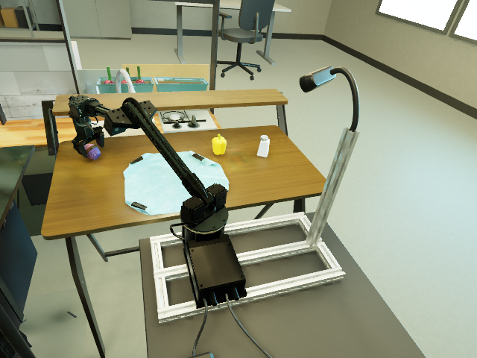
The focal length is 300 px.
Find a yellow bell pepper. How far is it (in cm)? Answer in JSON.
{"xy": [218, 142], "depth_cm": 101.1}
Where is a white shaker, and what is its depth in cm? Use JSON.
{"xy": [264, 144], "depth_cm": 103.8}
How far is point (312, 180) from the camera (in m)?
0.98
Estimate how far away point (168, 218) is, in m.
0.79
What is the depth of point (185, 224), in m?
0.57
